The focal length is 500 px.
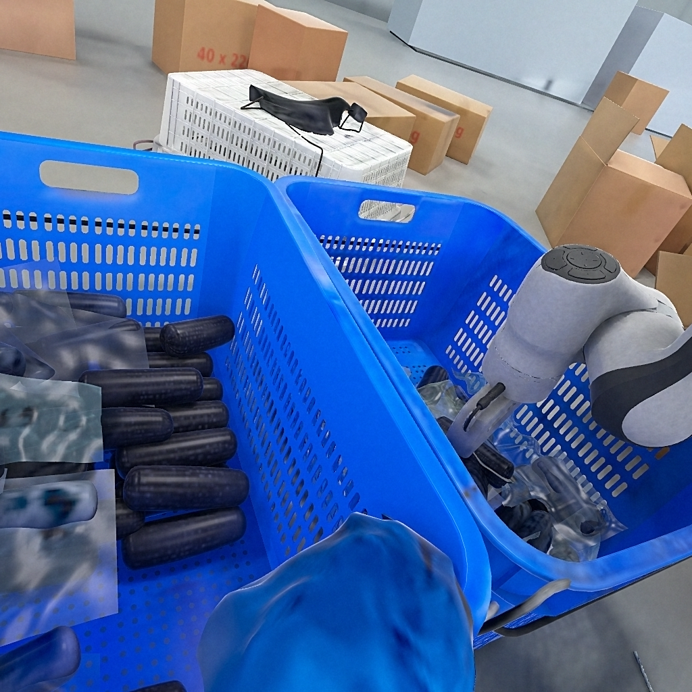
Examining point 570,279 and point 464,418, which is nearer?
point 570,279

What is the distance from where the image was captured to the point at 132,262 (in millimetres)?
928

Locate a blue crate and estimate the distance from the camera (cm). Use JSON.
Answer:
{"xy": [356, 380], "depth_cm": 42.6}

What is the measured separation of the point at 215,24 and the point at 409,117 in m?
0.76

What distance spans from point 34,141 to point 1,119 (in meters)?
0.89

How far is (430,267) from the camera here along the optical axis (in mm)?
1301

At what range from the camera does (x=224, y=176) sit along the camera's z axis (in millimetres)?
640

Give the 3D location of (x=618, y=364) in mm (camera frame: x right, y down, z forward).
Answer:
(255, 17, 468)

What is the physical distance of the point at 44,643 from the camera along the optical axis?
0.40 metres

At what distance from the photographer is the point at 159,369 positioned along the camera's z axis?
22.73 inches

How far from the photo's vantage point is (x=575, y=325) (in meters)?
0.49

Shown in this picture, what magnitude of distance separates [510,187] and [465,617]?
2.15m

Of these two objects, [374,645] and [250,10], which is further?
[250,10]

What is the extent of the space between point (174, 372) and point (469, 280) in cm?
55.1

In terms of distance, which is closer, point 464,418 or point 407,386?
point 407,386

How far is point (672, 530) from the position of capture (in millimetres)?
598

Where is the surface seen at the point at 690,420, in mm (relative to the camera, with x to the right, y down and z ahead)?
(303, 66, 438)

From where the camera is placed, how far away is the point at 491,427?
1.958 feet
